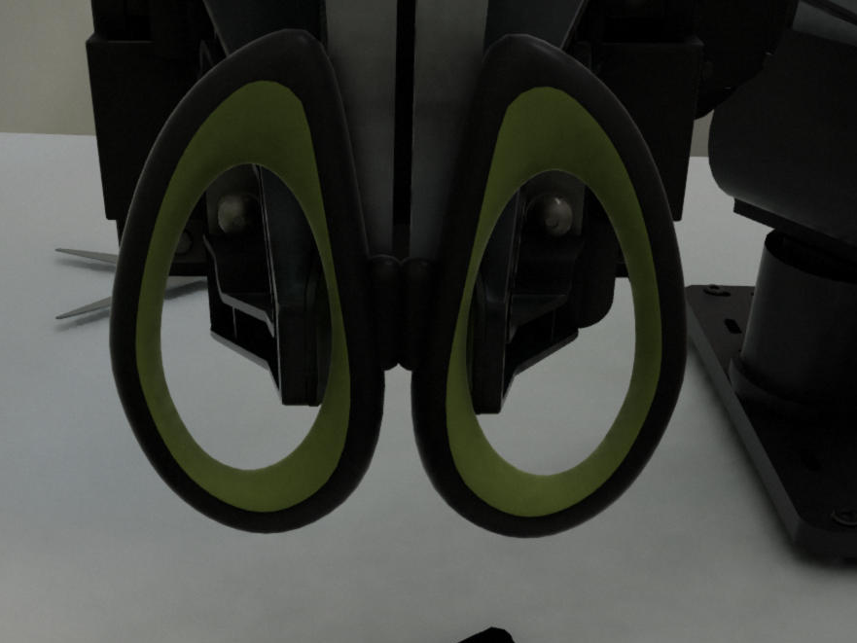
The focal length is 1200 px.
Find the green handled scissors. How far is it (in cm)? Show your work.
Pixel: (468, 104)
Endpoints: (128, 211), (673, 222)
Size in the image = sqrt((673 - 128)^2 + (222 - 211)^2) = 545 px
True size ≈ 5.8 cm
Distance = focal length * true size / size in the image = 1200 * 5.8 / 545 = 12.8 cm
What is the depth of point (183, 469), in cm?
13.4
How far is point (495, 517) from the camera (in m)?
0.14
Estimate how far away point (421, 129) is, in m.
0.13
